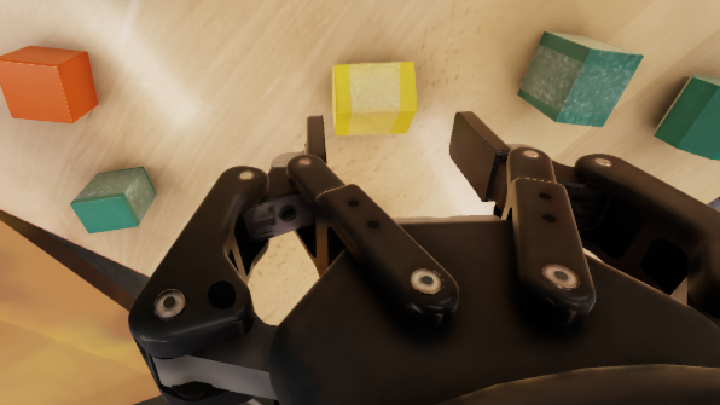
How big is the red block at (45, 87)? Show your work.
True size ≈ 4.3 cm
Edges: (37, 46), (53, 121)
Size in the image = sqrt((53 - 37)^2 + (121 - 46)^2) = 77 px
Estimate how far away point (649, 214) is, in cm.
9.4
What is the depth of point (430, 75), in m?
0.211
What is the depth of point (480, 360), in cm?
6.1
